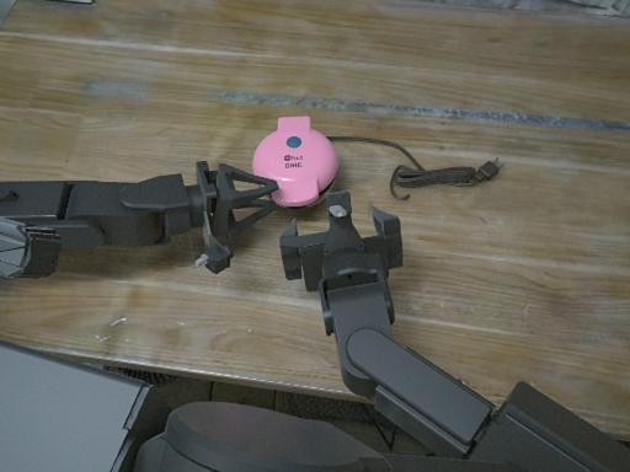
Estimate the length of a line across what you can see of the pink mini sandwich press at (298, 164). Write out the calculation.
Actual size ≈ 12.0 cm
Edges: (263, 139), (330, 188)
Size in pixels = √((330 − 263)² + (188 − 139)²) = 83 px
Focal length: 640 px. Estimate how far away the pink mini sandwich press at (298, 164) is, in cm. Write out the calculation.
Distance = focal length × actual size / size in pixels = 640 × 12.0 / 83 = 92.5 cm
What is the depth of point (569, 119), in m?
1.010
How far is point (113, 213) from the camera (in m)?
0.773
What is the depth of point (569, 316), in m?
0.835
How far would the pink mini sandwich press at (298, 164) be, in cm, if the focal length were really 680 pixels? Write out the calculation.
Distance = focal length × actual size / size in pixels = 680 × 12.0 / 83 = 98.3 cm
